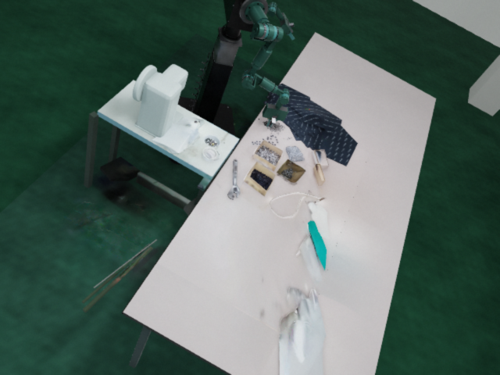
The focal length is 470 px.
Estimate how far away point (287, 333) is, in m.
2.292
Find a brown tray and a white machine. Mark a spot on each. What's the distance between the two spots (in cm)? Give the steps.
Brown tray: at (301, 171), depth ≈ 299.7 cm
White machine: at (173, 130), depth ≈ 285.9 cm
Offset in the image plane ≈ 83.3 cm
Depth offset = 299.7 - 285.9 = 13.8 cm
Straight-line distance = √(offset in the image plane² + depth offset²) = √(83.3² + 13.8²) = 84.4 cm
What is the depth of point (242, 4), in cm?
255.2
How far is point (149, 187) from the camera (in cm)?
327.5
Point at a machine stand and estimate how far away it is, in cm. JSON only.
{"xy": [124, 107], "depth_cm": 290.0}
